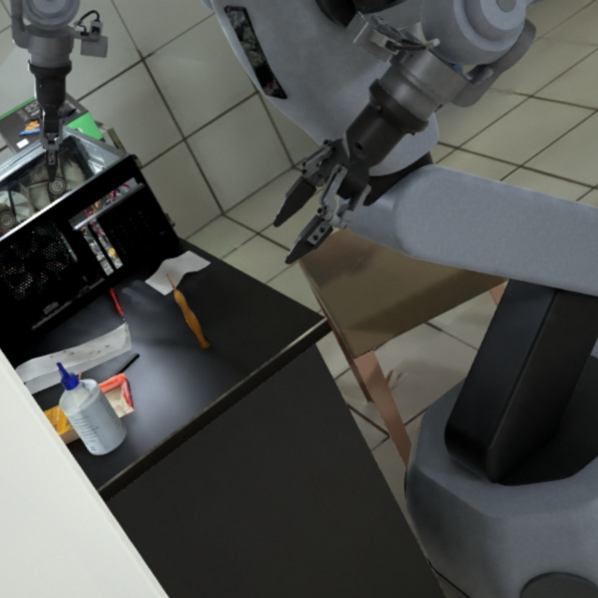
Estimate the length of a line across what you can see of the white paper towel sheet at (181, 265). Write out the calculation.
Actual size ≈ 9.6 cm
Edges: (152, 286), (197, 254)
Apparent size = sqrt((197 - 152)^2 + (286 - 254)^2) = 55 px
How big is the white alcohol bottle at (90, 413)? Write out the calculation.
Actual size ≈ 10.5 cm
Edges: (74, 388), (114, 449)
Apparent size = sqrt((114 - 74)^2 + (449 - 388)^2) = 73 px
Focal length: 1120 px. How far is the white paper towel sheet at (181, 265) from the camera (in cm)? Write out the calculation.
Distance = focal length * actual size / apparent size = 1120 * 9.6 / 55 = 195.5 cm
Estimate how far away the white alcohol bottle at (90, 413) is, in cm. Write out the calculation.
Distance = focal length * actual size / apparent size = 1120 * 10.5 / 73 = 161.1 cm
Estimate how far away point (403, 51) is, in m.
1.078
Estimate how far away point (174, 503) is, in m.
1.594
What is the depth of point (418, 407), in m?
2.592
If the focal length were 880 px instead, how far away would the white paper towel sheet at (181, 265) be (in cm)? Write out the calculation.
Distance = focal length * actual size / apparent size = 880 * 9.6 / 55 = 153.6 cm
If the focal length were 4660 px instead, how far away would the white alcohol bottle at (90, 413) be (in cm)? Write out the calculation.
Distance = focal length * actual size / apparent size = 4660 * 10.5 / 73 = 670.3 cm
